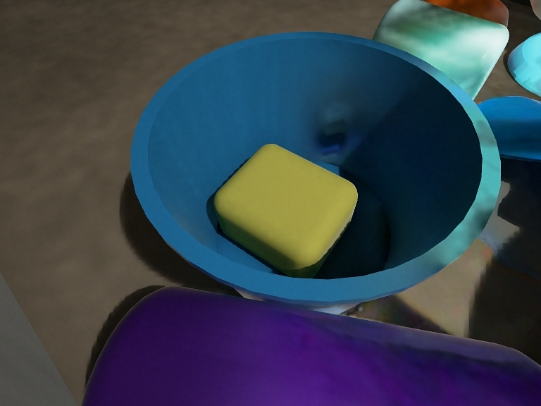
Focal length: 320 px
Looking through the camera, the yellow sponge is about 0.199 m away.
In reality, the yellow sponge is 0.082 m wide.
